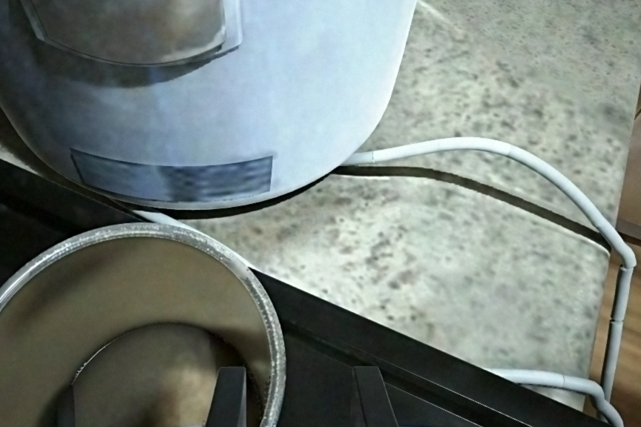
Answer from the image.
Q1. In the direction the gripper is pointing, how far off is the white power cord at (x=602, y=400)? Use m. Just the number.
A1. 0.137

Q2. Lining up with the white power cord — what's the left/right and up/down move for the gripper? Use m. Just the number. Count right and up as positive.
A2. (+0.167, -0.076)

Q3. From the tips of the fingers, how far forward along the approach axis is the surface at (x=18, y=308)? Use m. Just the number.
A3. 0.048

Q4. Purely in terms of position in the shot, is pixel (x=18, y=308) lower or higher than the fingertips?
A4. higher

